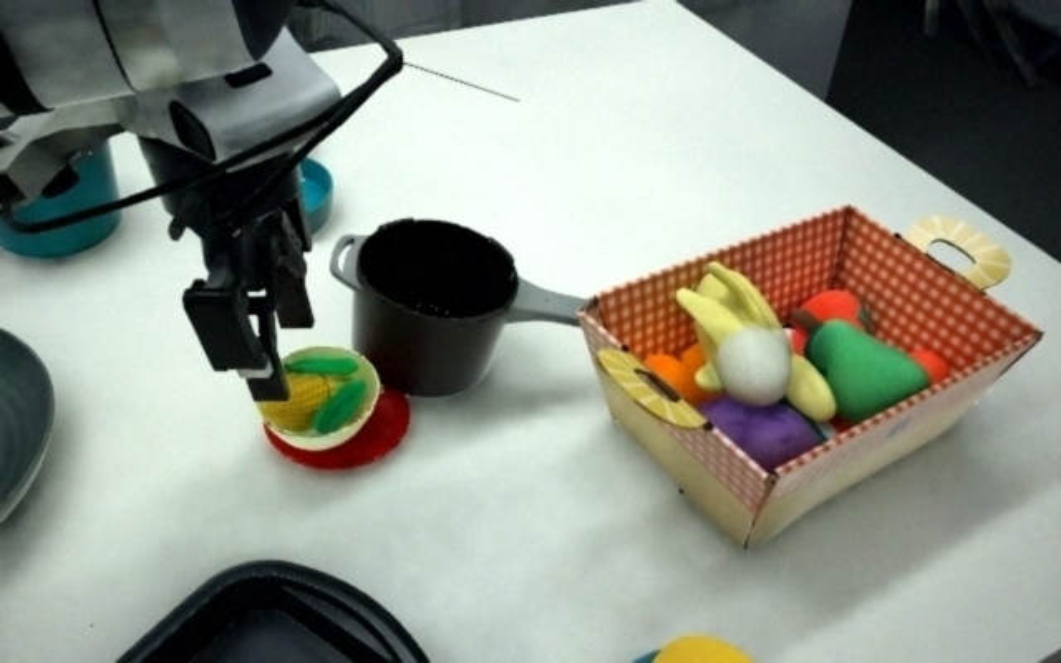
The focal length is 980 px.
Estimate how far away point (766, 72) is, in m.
1.164
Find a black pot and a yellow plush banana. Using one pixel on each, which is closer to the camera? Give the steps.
Black pot: at (430, 299), depth: about 77.5 cm
Yellow plush banana: at (748, 322), depth: about 64.8 cm
Comparison: 64.8 < 77.5
Answer: yellow plush banana
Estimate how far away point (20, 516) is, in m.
0.611
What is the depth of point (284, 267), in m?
0.606
